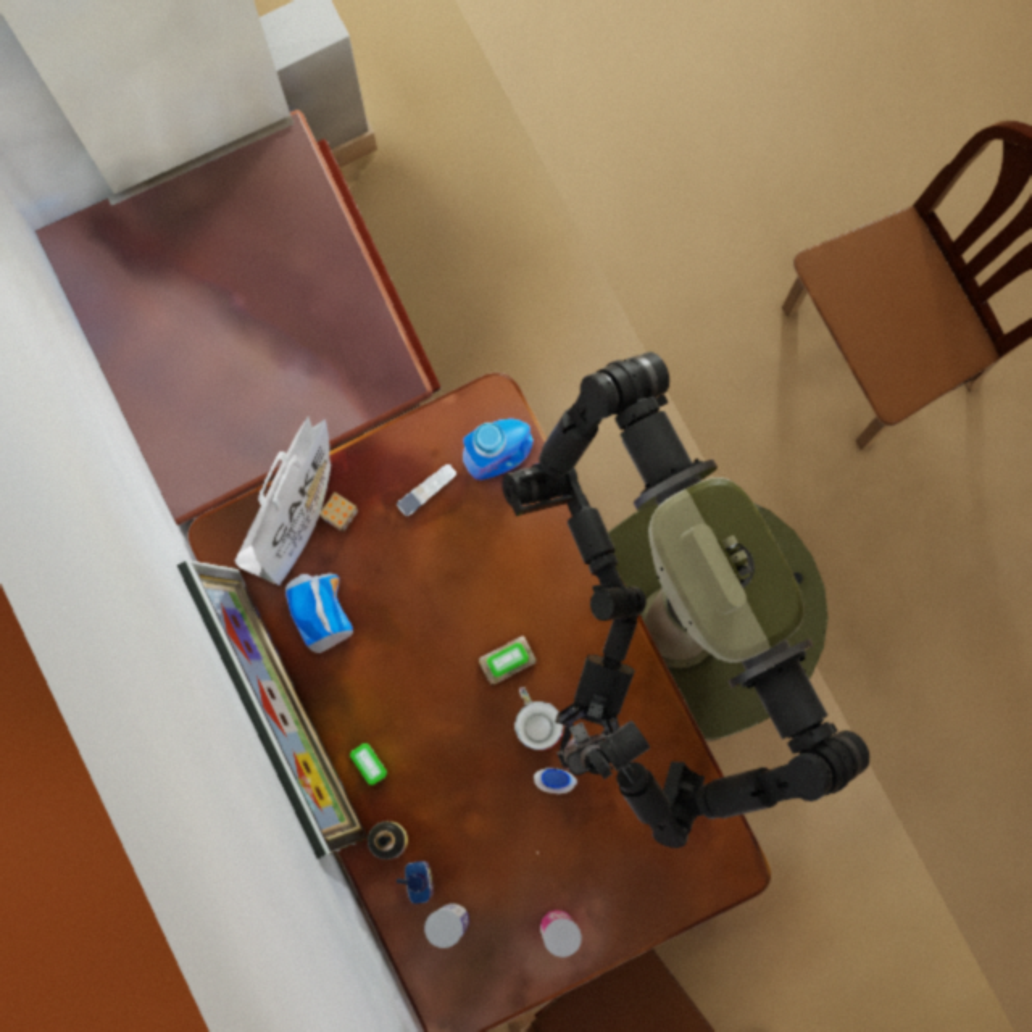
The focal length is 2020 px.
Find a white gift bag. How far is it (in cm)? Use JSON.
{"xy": [295, 503], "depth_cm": 397.4}
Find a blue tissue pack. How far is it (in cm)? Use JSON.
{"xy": [300, 594], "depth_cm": 412.6}
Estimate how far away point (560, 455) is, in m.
3.79
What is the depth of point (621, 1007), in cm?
442.3
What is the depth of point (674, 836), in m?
3.73
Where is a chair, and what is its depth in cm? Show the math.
Location: (910, 332)
Edges: (895, 212), (996, 363)
Span in the image = sqrt((996 - 895)^2 + (363 - 212)^2) = 182 px
Real span: about 42.1 cm
Depth = focal length * real span / span in the image = 2020 * 42.1 / 182 = 467.3 cm
